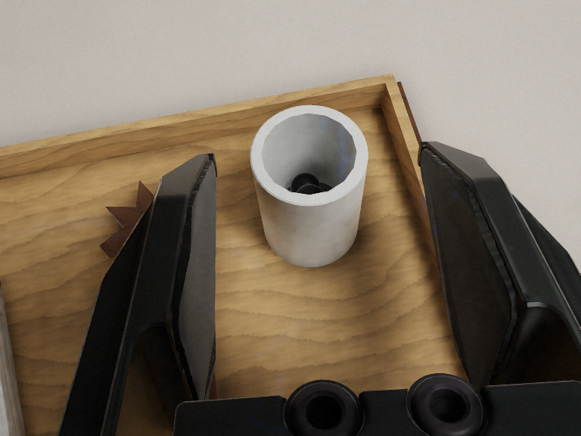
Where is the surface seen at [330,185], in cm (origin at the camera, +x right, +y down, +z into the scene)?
(1.0, -0.8, 14.7)

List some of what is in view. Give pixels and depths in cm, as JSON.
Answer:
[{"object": "cup", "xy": [338, 160], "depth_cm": 13.4}]

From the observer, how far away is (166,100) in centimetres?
17.4

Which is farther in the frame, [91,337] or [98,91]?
[98,91]

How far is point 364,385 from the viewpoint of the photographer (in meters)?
0.13

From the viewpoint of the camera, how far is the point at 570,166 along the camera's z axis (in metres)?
0.16

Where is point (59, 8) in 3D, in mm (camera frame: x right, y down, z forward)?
(-76, -69, 192)

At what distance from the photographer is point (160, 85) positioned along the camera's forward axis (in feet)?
0.58

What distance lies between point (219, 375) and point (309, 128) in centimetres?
6.0

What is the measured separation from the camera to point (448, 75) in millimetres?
173

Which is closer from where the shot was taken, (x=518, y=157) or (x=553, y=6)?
(x=518, y=157)

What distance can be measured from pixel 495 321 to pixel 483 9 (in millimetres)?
132

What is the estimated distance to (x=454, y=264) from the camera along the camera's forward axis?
0.337 ft

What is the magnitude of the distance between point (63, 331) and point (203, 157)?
5.8cm

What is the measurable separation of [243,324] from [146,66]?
0.09 metres

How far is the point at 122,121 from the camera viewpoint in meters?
0.17

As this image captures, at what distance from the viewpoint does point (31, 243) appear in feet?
0.49

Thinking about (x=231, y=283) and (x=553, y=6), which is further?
(x=553, y=6)
